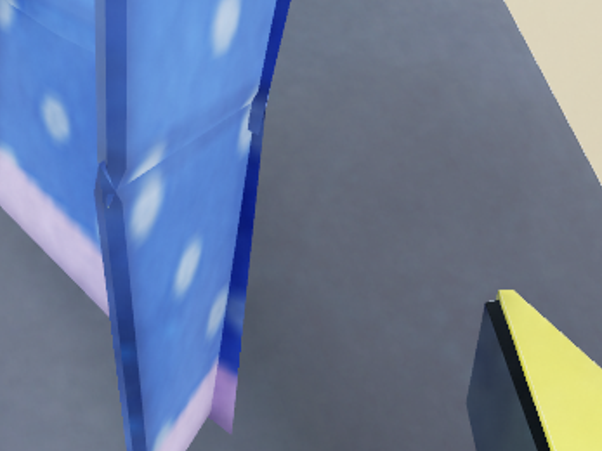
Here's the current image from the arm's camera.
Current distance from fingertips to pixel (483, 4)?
0.311 metres

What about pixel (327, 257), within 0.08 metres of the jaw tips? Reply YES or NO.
NO

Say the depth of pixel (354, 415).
0.315 metres

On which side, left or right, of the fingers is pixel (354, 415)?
right

